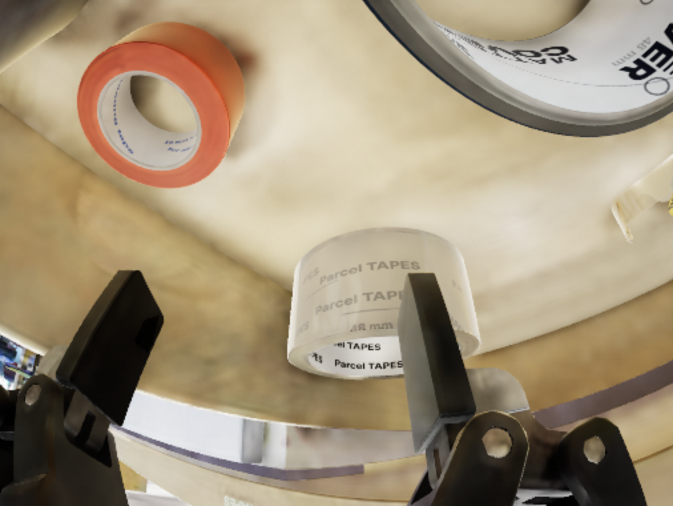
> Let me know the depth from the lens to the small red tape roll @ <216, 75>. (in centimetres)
6.7 centimetres
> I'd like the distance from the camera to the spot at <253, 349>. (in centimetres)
15.4 centimetres
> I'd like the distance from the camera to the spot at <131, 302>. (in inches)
2.7 inches
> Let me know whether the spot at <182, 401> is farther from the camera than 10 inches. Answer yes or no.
no
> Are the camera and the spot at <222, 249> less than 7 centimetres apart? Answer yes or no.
no
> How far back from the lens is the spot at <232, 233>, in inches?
5.8 inches
